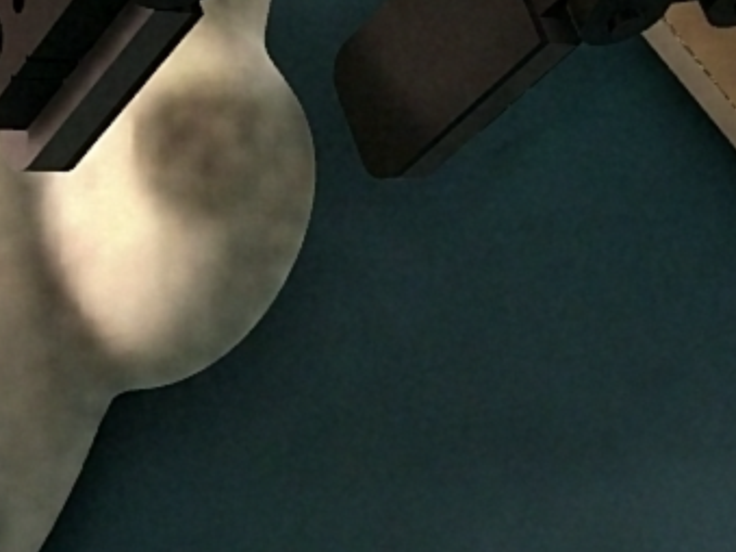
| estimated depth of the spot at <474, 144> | 319 mm |
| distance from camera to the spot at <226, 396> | 295 mm |
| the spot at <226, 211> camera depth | 250 mm |
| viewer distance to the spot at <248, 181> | 251 mm |
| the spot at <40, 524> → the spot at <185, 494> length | 23 mm |
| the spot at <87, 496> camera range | 286 mm |
